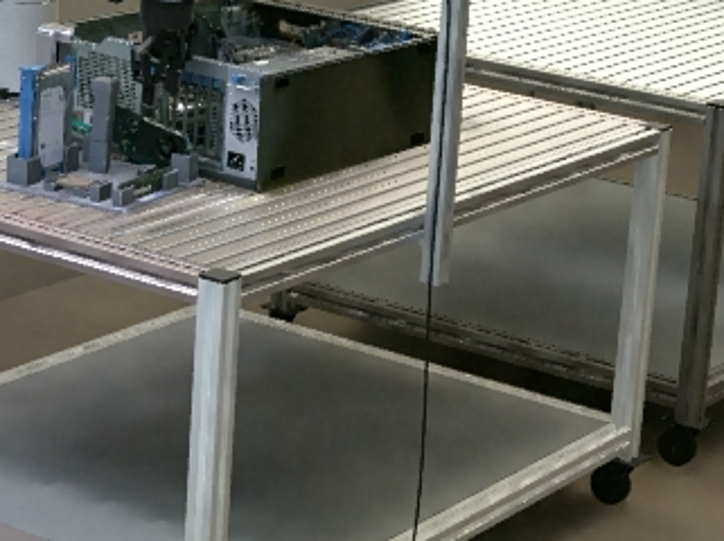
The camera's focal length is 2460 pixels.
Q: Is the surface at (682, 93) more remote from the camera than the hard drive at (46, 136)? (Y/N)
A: Y.
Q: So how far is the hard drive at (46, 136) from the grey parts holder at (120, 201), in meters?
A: 0.2 m.
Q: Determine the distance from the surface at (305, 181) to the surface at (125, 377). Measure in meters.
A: 0.8 m.
